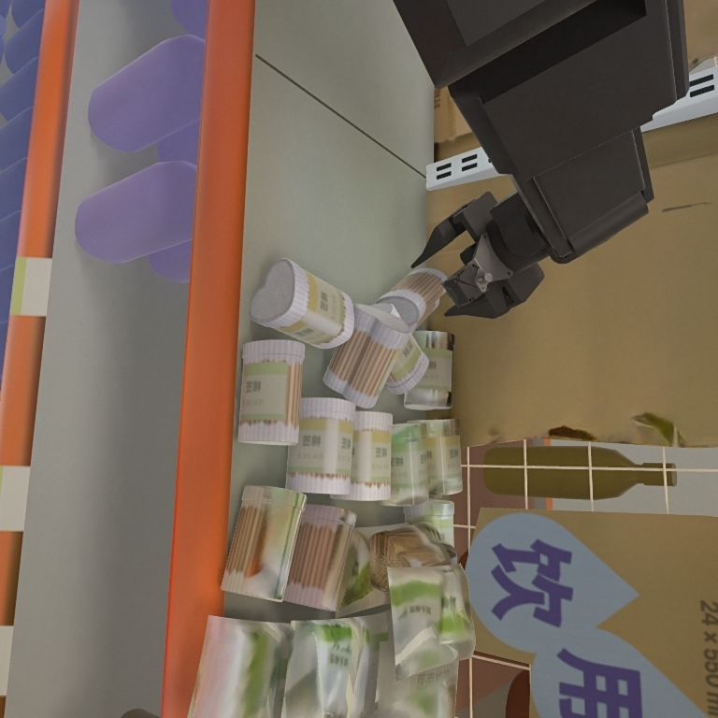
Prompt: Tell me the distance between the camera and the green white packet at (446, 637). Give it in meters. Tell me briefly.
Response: Roughly 0.483 meters.

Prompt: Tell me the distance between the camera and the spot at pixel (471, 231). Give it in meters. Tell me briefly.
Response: Roughly 0.556 meters.

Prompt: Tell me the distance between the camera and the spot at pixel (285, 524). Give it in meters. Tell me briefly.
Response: Roughly 0.434 meters.

